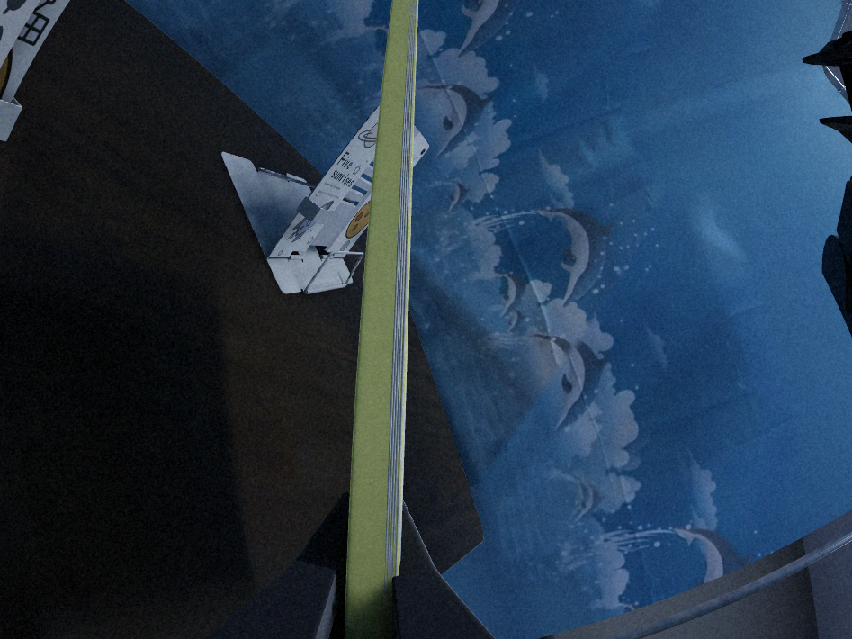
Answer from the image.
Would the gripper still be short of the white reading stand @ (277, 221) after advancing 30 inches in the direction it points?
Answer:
no
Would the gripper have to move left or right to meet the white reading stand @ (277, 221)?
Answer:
left
